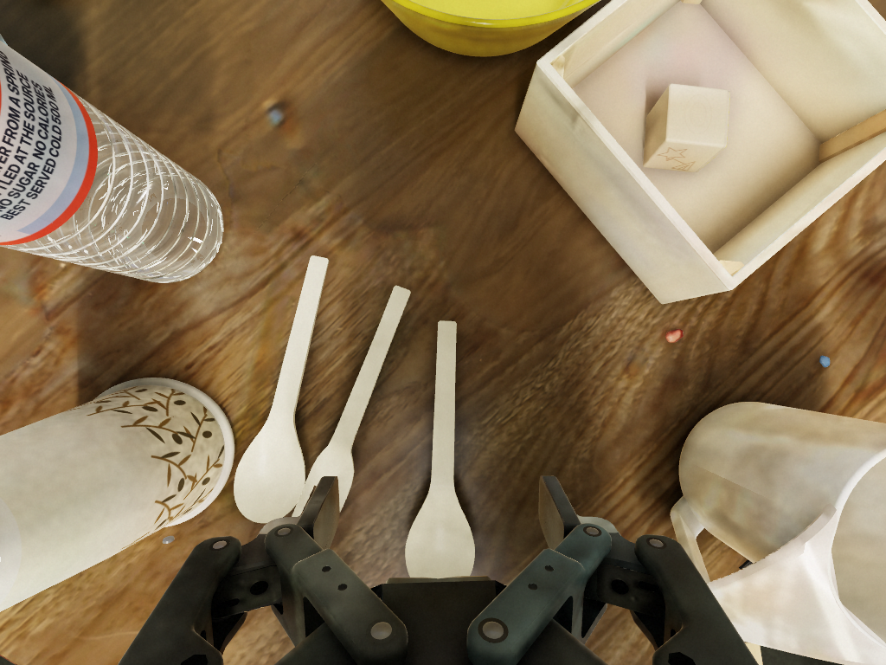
Q: What is the wooden block cube's position relative to the fingertips, in the tool frame, in meters? Leave out the unit. Count right and down and forward as positive.
A: [0.120, -0.163, 0.045]
Q: Moving forward 0.03 m along where it's aimed, does the hand stay short of the fork?
A: yes
Q: Give the end-effector-frame move to the spot at pixel (875,209), all three parts. (in meters) Leave out the unit. Positive means right and down and forward.
A: [0.250, -0.129, 0.075]
